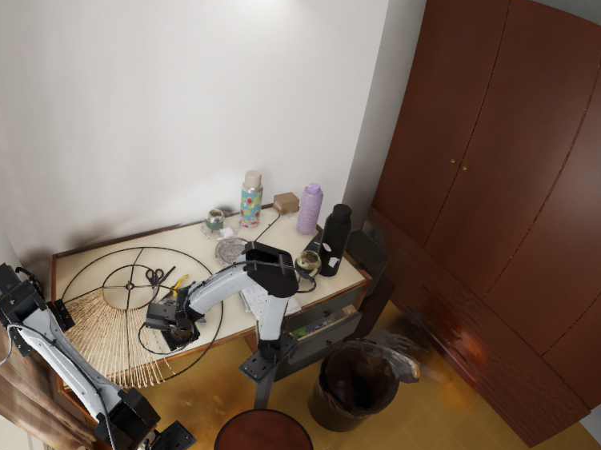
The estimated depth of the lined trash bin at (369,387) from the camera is five feet.
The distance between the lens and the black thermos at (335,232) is four feet.
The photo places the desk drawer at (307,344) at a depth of four feet.
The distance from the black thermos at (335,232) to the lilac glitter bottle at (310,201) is one foot.
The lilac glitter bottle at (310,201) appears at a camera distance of four feet.
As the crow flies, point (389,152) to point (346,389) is five feet.
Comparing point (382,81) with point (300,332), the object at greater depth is point (382,81).
